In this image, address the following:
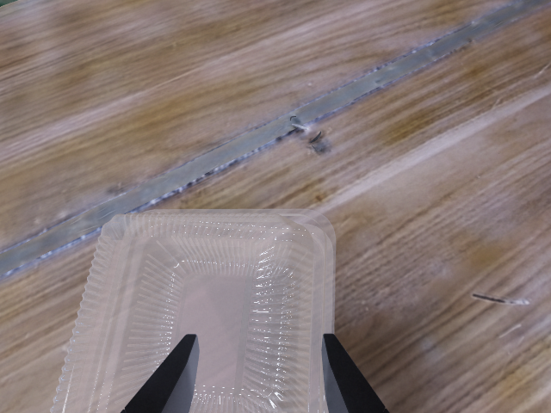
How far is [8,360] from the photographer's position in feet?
0.749

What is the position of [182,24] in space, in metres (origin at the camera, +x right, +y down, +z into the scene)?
(-0.092, -0.179, 0.338)

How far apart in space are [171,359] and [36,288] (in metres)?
0.190

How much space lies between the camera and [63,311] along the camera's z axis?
240 millimetres

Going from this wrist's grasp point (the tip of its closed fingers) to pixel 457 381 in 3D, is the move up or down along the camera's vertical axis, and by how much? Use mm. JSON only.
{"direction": "down", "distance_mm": 62}

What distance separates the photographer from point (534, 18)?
0.339 metres

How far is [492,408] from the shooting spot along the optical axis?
21.7 cm

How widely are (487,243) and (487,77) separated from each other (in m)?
0.159

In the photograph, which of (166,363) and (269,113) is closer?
(166,363)

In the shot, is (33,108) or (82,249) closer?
(82,249)

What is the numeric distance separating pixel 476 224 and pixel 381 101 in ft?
0.420

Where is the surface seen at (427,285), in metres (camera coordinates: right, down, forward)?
(0.108, 0.056, 0.245)

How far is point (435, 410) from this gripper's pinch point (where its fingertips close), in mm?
158

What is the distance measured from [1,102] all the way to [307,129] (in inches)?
10.69

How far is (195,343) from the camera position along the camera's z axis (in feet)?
0.409

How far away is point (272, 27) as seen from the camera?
33.5 cm

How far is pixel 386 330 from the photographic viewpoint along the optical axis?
9.22 inches

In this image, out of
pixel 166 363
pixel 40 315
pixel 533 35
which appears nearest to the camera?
pixel 166 363

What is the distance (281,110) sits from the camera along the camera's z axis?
30.0 centimetres

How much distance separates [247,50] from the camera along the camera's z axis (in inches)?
12.80

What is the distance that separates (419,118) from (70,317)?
31.3 centimetres

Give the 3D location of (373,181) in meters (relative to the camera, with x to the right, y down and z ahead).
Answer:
(0.078, -0.020, 0.275)

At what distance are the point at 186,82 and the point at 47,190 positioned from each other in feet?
0.481

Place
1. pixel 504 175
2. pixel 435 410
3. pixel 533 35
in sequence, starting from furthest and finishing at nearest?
pixel 533 35
pixel 504 175
pixel 435 410

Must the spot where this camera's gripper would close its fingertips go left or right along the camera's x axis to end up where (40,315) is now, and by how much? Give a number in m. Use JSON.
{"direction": "left", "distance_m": 0.158}

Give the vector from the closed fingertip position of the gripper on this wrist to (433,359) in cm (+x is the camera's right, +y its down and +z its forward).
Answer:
(11.0, 4.9, 9.8)

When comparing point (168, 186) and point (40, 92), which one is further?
point (40, 92)
